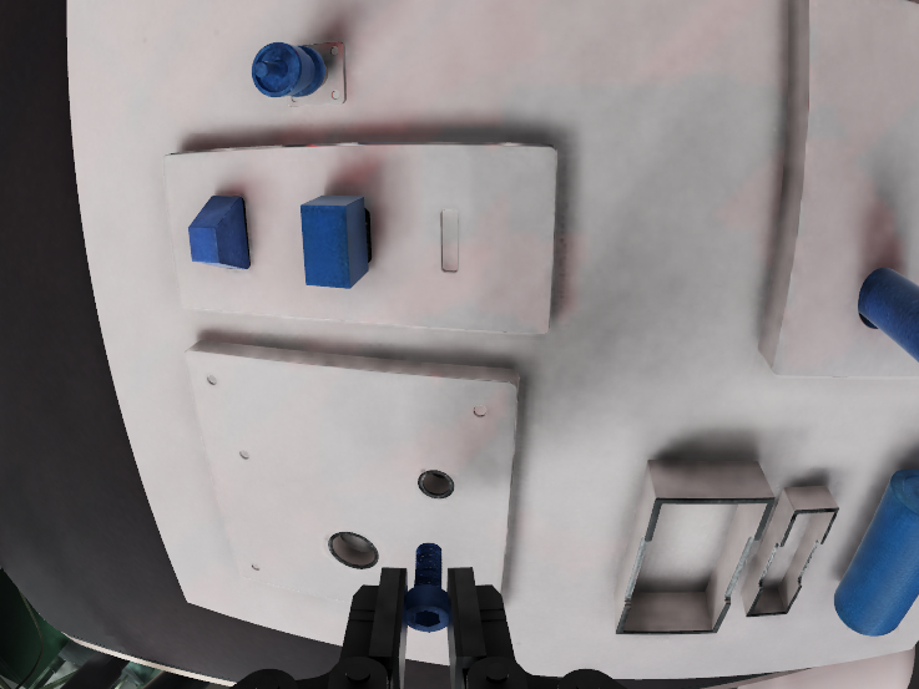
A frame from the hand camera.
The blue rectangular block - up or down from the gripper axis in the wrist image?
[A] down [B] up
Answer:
[B] up
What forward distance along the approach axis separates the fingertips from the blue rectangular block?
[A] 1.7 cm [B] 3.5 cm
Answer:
[A] 1.7 cm
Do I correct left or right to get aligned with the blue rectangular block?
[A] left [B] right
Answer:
[A] left
